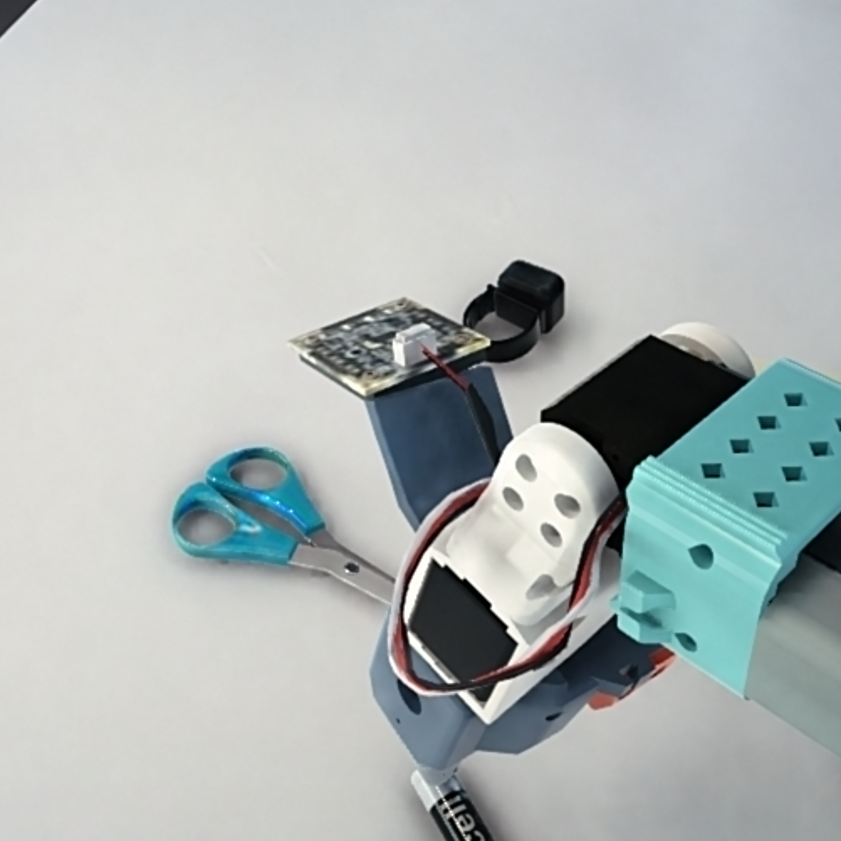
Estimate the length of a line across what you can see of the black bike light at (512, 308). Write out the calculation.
Physical size ≈ 3.4 cm
Opposite edges: (488, 284), (539, 335)
Size in pixels = √((539 − 488)² + (335 − 284)²) = 72 px
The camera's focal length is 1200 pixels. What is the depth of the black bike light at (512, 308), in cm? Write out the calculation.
Distance = focal length × physical size / size in pixels = 1200 × 3.4 / 72 = 56.7 cm
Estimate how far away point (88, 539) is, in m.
0.472
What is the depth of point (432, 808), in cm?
39.1
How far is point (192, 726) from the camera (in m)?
0.419
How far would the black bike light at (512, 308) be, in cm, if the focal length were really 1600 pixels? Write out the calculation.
Distance = focal length × physical size / size in pixels = 1600 × 3.4 / 72 = 75.6 cm
